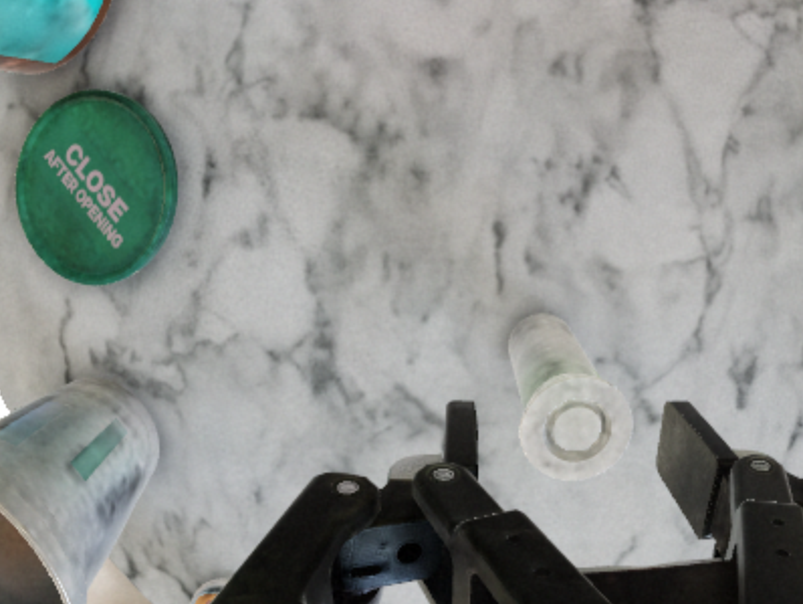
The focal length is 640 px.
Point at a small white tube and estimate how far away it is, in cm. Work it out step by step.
Pixel: (541, 352)
Endpoints: (512, 368), (576, 341)
Size in pixels = sqrt((576 - 512)^2 + (368 - 341)^2) = 69 px
True size ≈ 2.6 cm
Depth = focal length * true size / size in pixels = 640 * 2.6 / 69 = 24.1 cm
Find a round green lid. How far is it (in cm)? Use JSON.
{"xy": [65, 188], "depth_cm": 24.4}
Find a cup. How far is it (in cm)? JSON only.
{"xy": [23, 510], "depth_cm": 16.2}
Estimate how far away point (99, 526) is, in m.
0.205
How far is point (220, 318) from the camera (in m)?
0.266
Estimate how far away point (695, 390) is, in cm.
27.9
